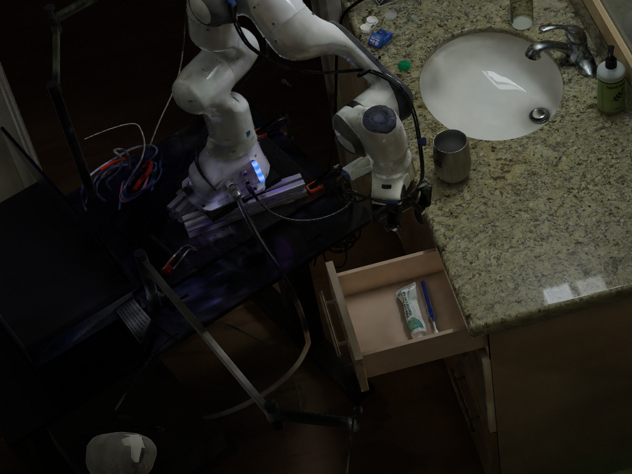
The distance separating the green soap pump bottle at (605, 88) and the spot at (81, 158) is roughly 1.28m.
Of the spot at (127, 453) and the metal tap at (580, 61), the one with the larger depth is the metal tap at (580, 61).
The estimated depth of the silver metal cup at (448, 144) from the camera is 3.48m.
From the viewpoint of this photo, the spot at (479, 221) is 3.38m away.
The camera depth at the blue floss container at (374, 40) is 3.83m.
Looking through the camera, the tap handle at (579, 35) is about 3.63m away.
The photo places the green soap pump bottle at (605, 88) at a depth of 3.50m.
